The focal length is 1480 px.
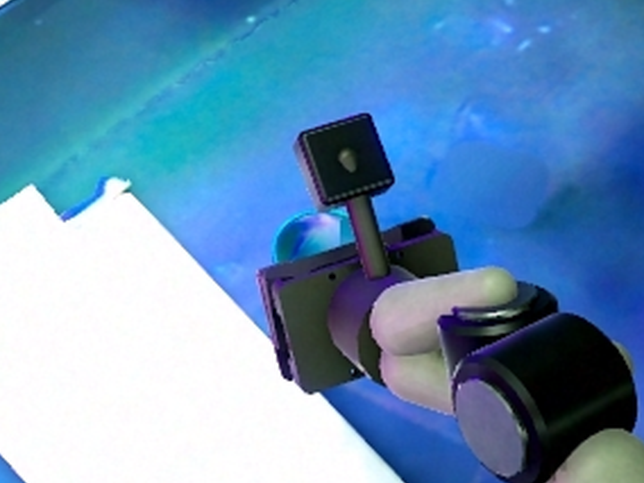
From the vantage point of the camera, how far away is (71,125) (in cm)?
110.3

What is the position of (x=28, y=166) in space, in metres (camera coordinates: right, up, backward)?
(-0.217, 0.055, -1.077)

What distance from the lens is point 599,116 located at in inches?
44.15

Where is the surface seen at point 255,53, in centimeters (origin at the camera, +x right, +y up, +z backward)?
(-5.2, 14.8, -115.4)

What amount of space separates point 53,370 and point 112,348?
0.041 metres

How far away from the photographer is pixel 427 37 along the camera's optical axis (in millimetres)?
1169

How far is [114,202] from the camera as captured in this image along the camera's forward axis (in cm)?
104.5

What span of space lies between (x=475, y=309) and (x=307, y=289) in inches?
4.56

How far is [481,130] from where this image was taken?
111.0cm

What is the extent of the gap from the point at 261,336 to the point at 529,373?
0.366m

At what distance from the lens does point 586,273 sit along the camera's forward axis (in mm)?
1032

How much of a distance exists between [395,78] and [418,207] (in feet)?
0.420

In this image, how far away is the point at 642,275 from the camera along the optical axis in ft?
3.387

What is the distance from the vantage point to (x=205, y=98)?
1.123 meters

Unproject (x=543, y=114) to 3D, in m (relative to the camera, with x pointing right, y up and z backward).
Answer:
(0.166, 0.096, -1.121)

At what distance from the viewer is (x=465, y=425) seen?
2.184 ft
